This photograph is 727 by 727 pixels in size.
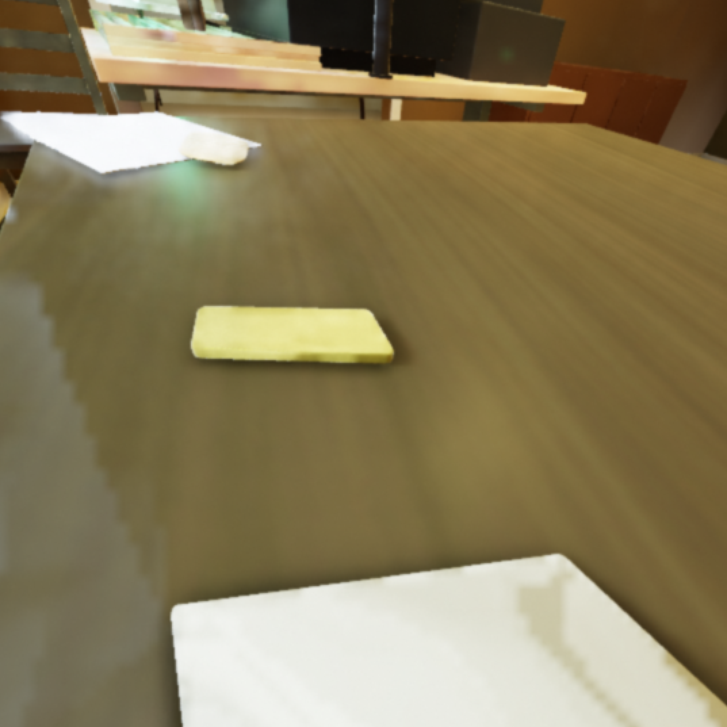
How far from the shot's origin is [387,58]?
0.720 metres

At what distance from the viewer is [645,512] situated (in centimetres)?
12.6

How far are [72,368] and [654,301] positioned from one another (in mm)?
325

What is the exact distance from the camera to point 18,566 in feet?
0.396

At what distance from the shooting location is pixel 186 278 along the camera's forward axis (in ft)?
0.746

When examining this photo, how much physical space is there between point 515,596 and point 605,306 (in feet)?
0.640

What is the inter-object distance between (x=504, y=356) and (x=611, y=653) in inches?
4.82

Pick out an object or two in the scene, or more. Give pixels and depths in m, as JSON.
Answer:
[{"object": "yellow rectangular block", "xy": [344, 335], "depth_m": 0.182}, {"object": "white paper", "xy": [84, 140], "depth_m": 0.391}]

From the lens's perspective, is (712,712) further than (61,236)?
No

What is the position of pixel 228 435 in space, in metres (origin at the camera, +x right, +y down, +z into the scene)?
(-0.048, 0.025, 0.151)

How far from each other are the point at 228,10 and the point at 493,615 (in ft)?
4.319

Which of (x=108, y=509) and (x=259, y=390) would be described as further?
(x=259, y=390)

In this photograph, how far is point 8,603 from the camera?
115mm

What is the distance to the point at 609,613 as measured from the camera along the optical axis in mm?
100

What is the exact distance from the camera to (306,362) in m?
0.180

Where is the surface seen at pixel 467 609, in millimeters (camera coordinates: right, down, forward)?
(28, 63, 99)

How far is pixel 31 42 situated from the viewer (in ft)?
4.579

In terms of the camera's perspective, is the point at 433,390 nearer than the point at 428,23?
Yes
